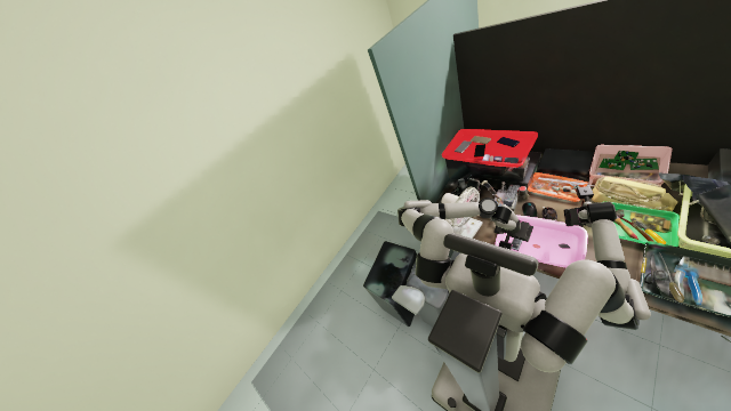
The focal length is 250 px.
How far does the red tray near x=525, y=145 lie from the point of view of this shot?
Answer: 128.7 centimeters.
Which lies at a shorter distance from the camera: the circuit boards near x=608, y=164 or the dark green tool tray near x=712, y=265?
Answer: The dark green tool tray.
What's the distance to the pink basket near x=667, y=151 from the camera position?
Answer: 106.6 centimeters.
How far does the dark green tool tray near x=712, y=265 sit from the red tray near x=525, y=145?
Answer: 76.2 centimeters.
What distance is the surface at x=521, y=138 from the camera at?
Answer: 133.4 centimeters.
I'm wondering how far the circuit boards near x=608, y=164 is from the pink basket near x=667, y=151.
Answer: 20.0 centimeters.
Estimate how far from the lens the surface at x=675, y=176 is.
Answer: 95.8 centimeters.
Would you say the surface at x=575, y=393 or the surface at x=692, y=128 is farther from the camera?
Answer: The surface at x=575, y=393.
